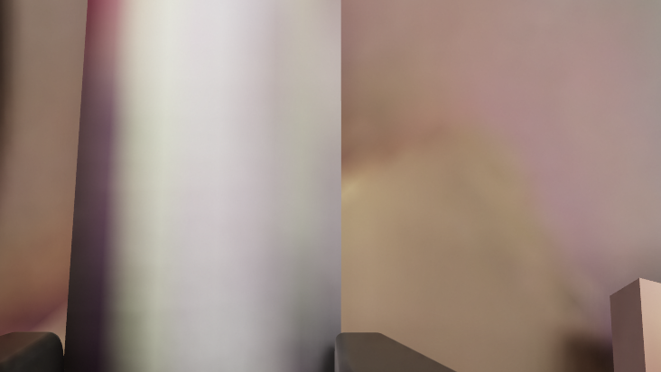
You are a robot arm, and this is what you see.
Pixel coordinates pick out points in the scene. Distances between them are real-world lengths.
Q1. Distance between point [50, 250] and point [299, 345] please
No need to be exact.
A1. Roughly 7 cm

Q2. Guess how far point [531, 69] is from the lens. No need to be exact.
A2. Roughly 16 cm

Q3. Let me know the depth of point [487, 90]. No need to be exact.
A3. Roughly 15 cm

